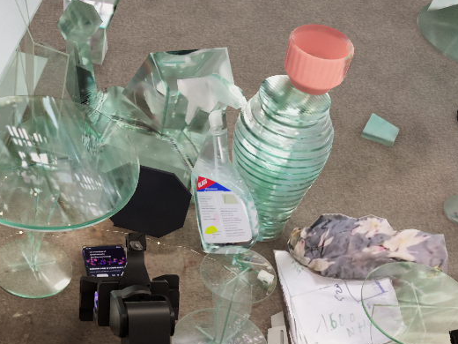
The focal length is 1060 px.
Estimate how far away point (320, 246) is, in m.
1.714
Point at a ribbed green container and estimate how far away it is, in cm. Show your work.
Location: (316, 62)
Endpoints: (238, 115), (332, 146)
Apparent size = √((332 - 238)² + (146 - 115)²) = 99 px
Actual size ≈ 15.4 cm
Distance from the camera = focal length · actual size / apparent size = 1060 · 15.4 / 99 = 164.9 cm
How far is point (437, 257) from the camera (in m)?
1.720
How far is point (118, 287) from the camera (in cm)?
149.9
